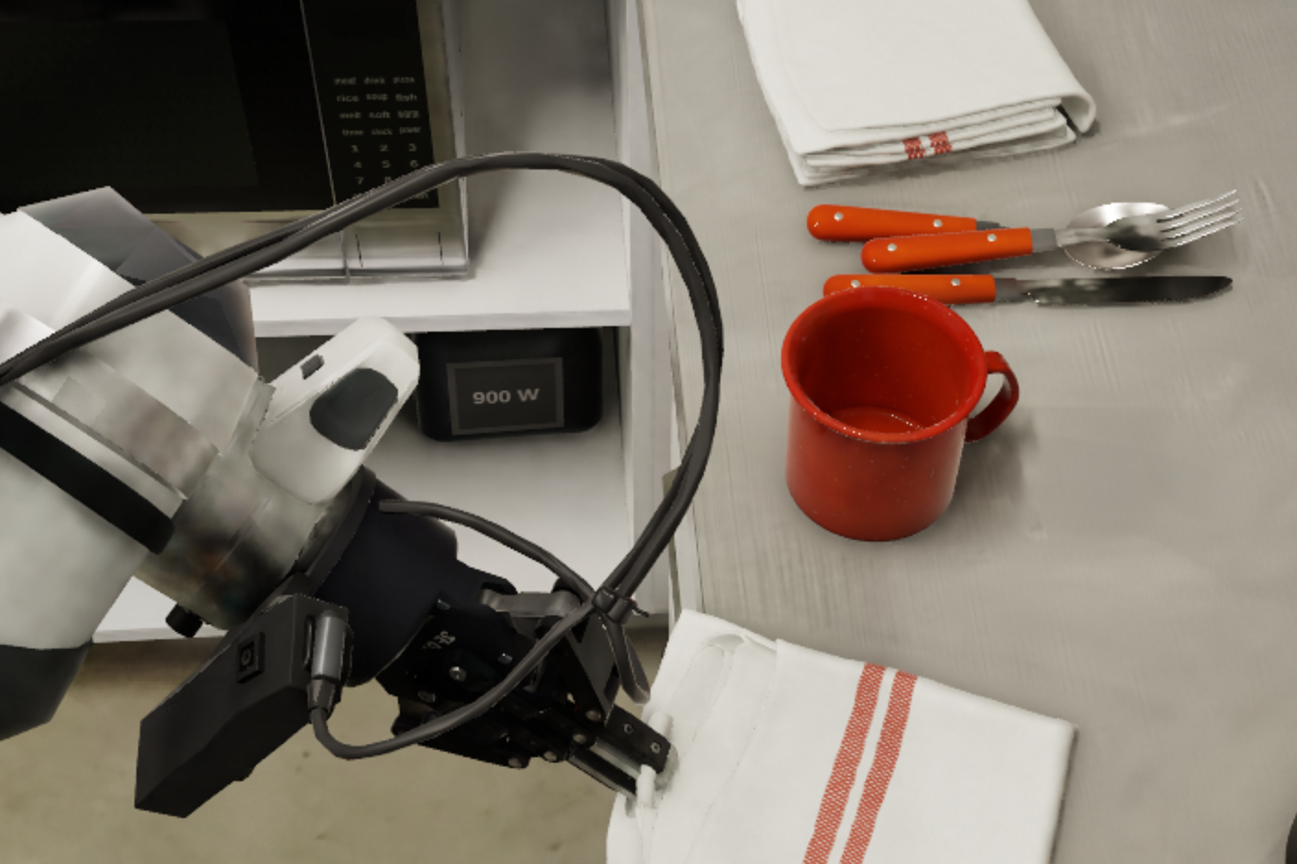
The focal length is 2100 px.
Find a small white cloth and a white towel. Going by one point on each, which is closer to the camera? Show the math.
Small white cloth: pixel (888, 54), depth ~ 110.6 cm
White towel: pixel (815, 861), depth ~ 86.1 cm
Compare the depths: 86.1 < 110.6
Closer: white towel
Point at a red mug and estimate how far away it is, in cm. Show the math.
Position in the image: (883, 430)
Opposite edges: (803, 513), (945, 304)
Span in the image = sqrt((945 - 803)**2 + (513 - 304)**2) = 253 px
Real span ~ 11.4 cm
Distance from the camera = focal length * real span / span in the image = 2100 * 11.4 / 253 = 94.6 cm
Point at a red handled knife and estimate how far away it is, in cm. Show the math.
Position in the image: (1156, 291)
Opposite edges: (821, 290), (1219, 290)
Span in the image = 1219 - 821 = 398 px
Real span ~ 20.5 cm
Distance from the camera = focal length * real span / span in the image = 2100 * 20.5 / 398 = 108.2 cm
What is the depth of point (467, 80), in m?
1.72
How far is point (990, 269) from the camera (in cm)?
107.1
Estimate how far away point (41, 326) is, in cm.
63.1
